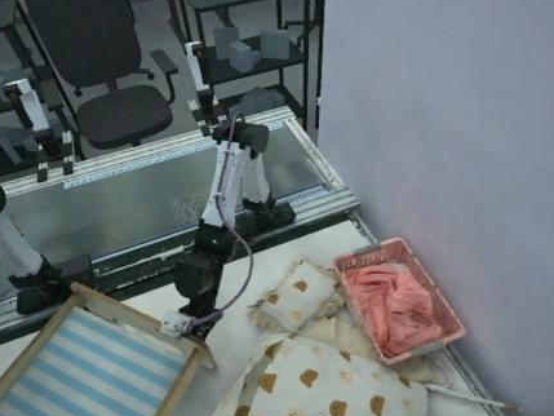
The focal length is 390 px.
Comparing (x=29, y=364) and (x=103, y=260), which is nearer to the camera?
(x=29, y=364)

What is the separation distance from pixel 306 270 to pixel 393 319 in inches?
9.78

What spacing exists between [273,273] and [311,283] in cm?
14.6

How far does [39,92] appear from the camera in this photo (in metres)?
2.191

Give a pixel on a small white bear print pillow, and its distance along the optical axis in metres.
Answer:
(318, 302), 0.985 metres

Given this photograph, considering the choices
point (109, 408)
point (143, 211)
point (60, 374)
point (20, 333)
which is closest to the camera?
point (109, 408)

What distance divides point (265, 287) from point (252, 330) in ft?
0.414

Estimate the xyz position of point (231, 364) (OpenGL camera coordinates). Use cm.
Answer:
(-10.9, -38.1, -95.0)

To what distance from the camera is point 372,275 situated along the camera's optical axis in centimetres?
102.2

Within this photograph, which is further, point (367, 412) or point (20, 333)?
point (20, 333)

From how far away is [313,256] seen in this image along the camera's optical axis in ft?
3.761

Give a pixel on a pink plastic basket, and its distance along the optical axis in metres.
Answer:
(337, 261), 1.047 metres

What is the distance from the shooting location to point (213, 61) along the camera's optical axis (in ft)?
7.700

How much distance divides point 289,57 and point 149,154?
4.107 ft

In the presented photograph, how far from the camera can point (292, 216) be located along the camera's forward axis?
47.67 inches

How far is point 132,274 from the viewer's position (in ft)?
3.693

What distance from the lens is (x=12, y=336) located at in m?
1.032

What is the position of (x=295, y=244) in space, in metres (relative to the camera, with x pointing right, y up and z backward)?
(0.055, -0.111, -1.176)

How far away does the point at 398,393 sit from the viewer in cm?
81.4
